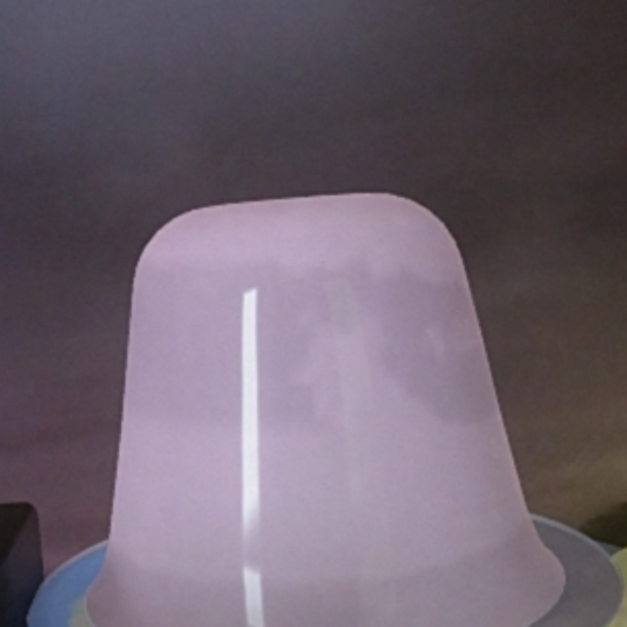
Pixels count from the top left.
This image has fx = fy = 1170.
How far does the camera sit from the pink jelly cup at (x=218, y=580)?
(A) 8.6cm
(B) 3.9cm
(A)
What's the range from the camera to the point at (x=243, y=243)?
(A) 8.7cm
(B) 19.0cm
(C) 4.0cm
(A)
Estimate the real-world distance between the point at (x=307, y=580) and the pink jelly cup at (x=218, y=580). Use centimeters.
0.7cm
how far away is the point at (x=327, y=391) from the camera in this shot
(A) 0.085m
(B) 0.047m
(A)
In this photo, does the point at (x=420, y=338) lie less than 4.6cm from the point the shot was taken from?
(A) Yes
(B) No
(B)
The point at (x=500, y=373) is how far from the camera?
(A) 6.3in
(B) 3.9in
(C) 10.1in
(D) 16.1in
(A)
